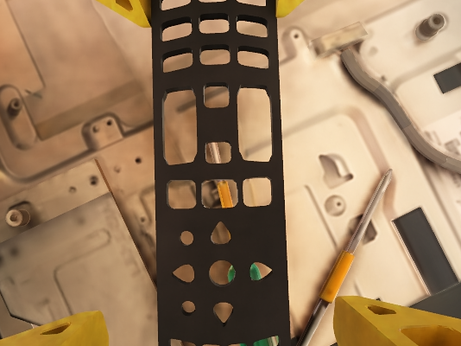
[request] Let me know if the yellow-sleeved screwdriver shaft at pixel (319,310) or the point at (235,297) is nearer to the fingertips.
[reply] the point at (235,297)
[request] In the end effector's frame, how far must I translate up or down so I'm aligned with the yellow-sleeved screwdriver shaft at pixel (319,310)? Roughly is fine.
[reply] down: 8 centimeters
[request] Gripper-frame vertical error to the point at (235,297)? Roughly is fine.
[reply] down: 1 centimeter
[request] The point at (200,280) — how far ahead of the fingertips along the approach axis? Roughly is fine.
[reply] 2 centimeters
